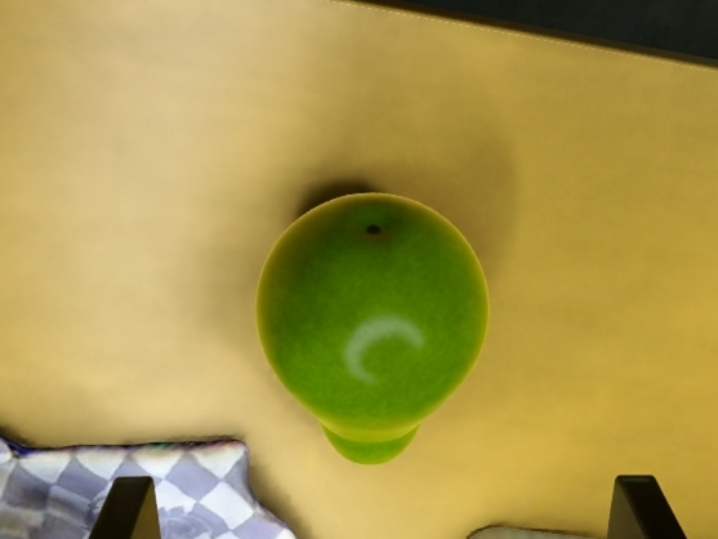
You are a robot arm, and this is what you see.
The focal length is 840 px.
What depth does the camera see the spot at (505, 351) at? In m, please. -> 0.289
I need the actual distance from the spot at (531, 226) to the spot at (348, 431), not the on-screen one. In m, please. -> 0.089
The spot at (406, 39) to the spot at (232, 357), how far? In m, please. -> 0.122
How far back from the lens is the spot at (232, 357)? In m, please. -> 0.290
